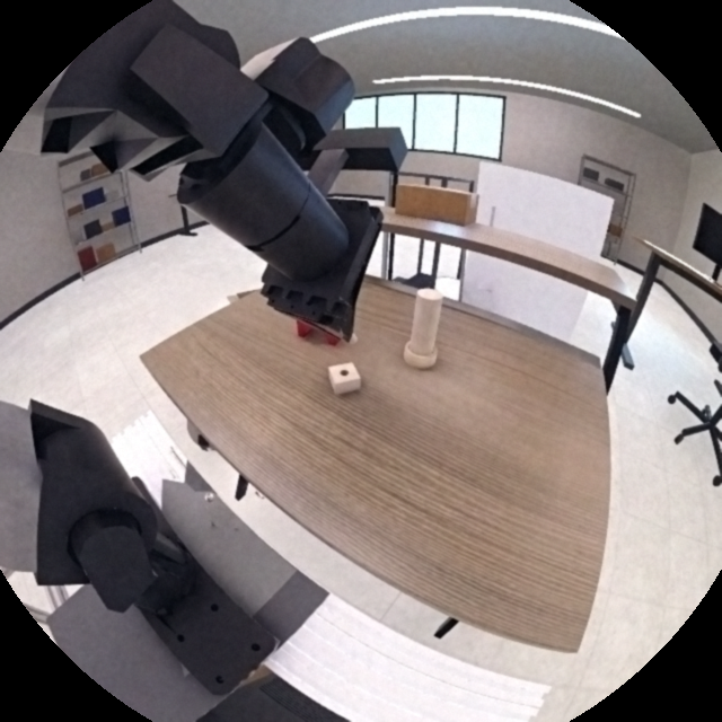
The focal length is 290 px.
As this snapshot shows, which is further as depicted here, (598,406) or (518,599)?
(598,406)

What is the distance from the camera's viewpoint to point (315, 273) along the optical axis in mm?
183

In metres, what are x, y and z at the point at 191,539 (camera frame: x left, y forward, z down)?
(0.141, 0.177, 0.148)

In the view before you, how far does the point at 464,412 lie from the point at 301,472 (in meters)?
0.178

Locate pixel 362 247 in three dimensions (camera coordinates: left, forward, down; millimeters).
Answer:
(-1, 188, -78)

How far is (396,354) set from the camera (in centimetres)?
37.2

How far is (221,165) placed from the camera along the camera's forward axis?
0.303ft

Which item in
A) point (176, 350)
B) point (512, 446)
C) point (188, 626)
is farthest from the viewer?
point (176, 350)

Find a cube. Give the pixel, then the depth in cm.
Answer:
(340, 382), 30.3 cm

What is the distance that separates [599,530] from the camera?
16.7 cm

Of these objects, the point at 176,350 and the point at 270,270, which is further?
the point at 176,350

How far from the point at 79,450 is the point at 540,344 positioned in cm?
53.3

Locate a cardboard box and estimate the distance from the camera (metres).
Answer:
(452, 207), 0.458 metres

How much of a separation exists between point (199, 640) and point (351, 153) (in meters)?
0.360

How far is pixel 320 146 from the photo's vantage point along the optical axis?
0.176m

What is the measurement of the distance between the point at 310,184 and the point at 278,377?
0.239m

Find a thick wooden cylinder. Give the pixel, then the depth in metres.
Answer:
[426, 299], 0.298 metres

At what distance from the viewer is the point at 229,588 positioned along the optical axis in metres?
0.151

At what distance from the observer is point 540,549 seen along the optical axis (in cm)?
16.7

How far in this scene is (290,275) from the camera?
18.6cm
